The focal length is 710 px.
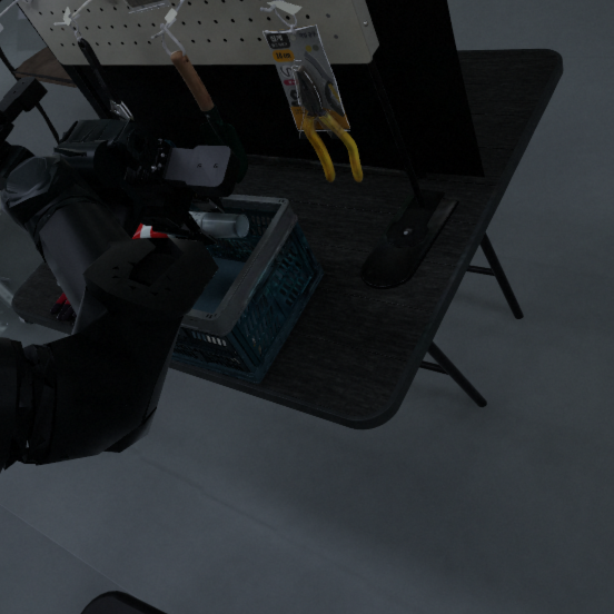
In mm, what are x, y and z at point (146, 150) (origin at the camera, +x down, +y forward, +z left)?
(-162, 718, 166)

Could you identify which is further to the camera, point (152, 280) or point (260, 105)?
point (260, 105)

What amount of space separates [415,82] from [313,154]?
0.910 feet

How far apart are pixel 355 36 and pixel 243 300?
1.124ft

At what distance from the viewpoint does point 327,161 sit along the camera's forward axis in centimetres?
88.4

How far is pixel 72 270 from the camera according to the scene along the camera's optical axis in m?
0.58

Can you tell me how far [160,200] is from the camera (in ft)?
2.60

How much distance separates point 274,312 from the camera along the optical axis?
3.091 ft

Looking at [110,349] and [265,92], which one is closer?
[110,349]

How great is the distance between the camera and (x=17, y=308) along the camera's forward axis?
1.22 metres

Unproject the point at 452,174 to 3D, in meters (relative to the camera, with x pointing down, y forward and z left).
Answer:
(-0.195, 1.030, -0.212)

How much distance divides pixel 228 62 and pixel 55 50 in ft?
1.19

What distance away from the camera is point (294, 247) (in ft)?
3.15

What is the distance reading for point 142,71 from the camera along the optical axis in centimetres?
117.6

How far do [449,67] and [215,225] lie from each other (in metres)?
0.35

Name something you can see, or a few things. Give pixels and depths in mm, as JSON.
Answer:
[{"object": "green garden trowel", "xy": [219, 129], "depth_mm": 936}, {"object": "black handled wrench", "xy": [117, 104], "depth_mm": 998}, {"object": "yellow handled pliers", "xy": [307, 104], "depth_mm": 808}]

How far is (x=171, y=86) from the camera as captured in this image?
46.30 inches

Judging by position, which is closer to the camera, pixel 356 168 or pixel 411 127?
pixel 356 168
